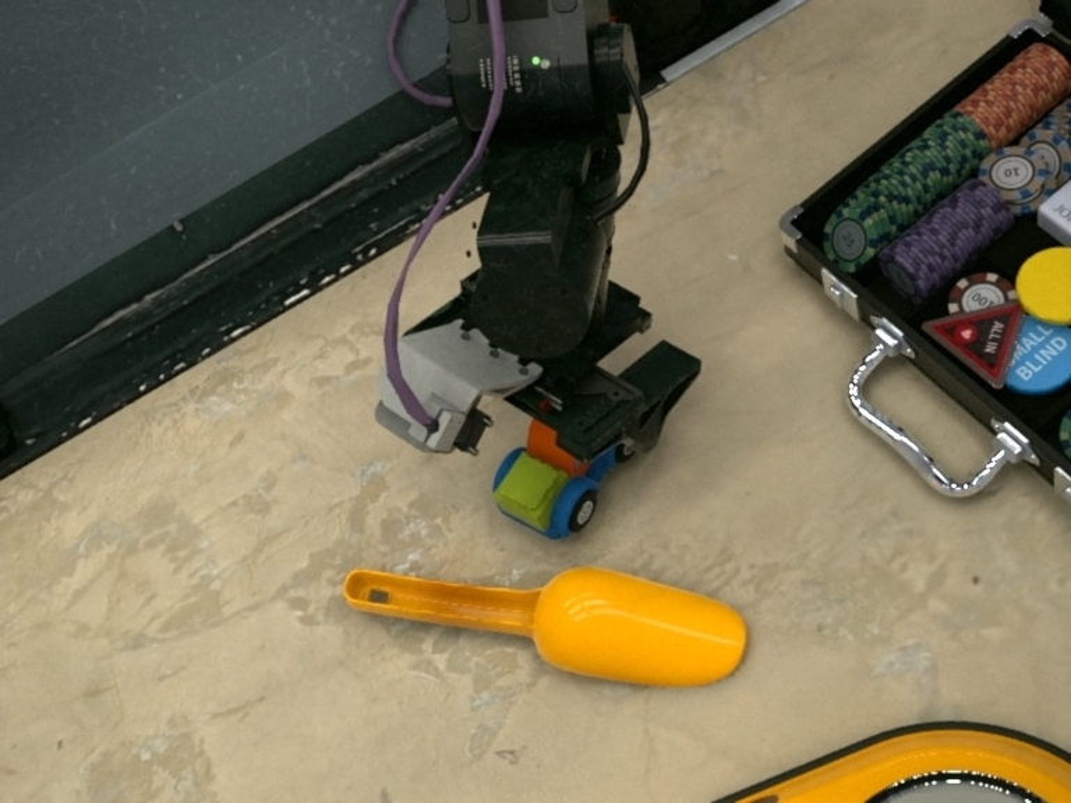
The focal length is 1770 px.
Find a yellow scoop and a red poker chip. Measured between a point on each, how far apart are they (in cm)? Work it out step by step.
Yellow scoop: at (660, 632), depth ≈ 95.9 cm
Red poker chip: at (972, 294), depth ≈ 101.9 cm
Offset in the image plane ≈ 26.2 cm
Depth offset = 101.9 - 95.9 = 6.0 cm
Total distance = √(offset in the image plane² + depth offset²) = √(26.2² + 6.0²) = 26.9 cm
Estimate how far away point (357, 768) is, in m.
0.993
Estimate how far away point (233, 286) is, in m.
1.174
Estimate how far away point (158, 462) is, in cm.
112.6
